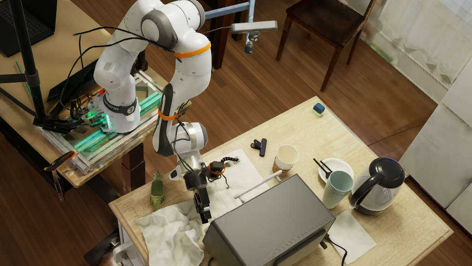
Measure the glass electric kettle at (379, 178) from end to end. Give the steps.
Real size ≈ 23.6 cm
Endpoints: (363, 213), (390, 157)
Size in the image = √((390 − 363)² + (213 − 157)²) = 62 px
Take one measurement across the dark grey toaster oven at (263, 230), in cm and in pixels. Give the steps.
Real size ≈ 39.7 cm
Endpoints: (214, 258), (320, 199)
Size in the image = √((320 − 214)² + (258 − 199)²) = 121 px
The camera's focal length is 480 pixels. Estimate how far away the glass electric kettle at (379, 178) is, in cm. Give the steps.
Depth = focal length × real size / size in the image = 480 × 23.6 / 62 = 182.7 cm
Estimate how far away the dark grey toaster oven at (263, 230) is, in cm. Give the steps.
Depth = focal length × real size / size in the image = 480 × 39.7 / 121 = 157.5 cm
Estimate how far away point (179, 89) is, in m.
1.477
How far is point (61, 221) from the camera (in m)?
2.603
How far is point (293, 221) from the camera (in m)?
1.541
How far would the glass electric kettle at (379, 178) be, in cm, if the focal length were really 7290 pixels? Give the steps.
Depth = focal length × real size / size in the image = 7290 × 23.6 / 62 = 2774.9 cm
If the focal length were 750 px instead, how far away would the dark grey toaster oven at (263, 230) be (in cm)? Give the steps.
Depth = focal length × real size / size in the image = 750 × 39.7 / 121 = 246.1 cm
